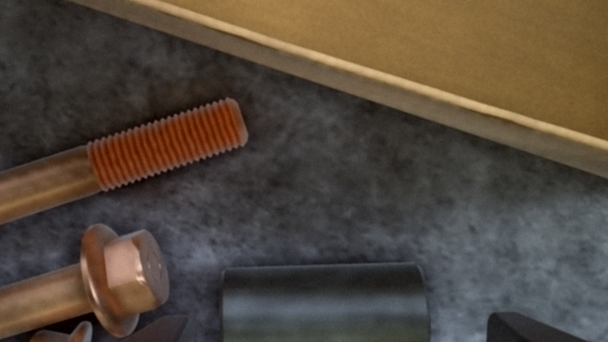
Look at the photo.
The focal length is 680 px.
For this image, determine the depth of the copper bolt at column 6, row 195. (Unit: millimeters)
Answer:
117
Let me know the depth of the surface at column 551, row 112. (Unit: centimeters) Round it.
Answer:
13
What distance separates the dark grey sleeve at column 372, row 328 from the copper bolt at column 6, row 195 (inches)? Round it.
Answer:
3
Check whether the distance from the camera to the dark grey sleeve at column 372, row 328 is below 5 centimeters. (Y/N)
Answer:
N
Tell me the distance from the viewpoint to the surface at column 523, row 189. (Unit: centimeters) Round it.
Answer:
13
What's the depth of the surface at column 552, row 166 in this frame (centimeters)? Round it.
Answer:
13
